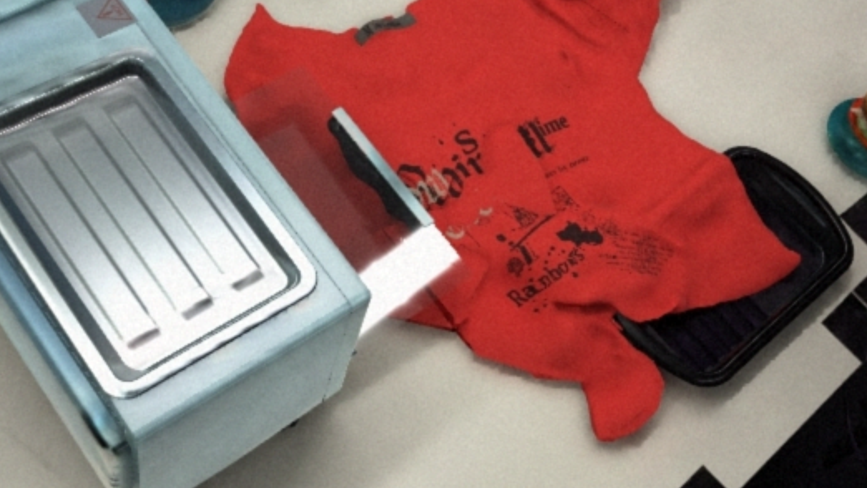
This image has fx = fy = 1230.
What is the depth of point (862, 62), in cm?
130.5
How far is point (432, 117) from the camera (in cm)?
114.3
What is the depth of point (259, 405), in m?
0.842
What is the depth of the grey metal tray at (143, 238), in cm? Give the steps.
True size ≈ 15.3 cm
Opposite edges: (28, 275), (224, 147)
Apparent size = sqrt((224 - 28)^2 + (275 - 147)^2) = 234 px
Depth = focal length * true size / apparent size = 1230 * 15.3 / 234 = 80.4 cm
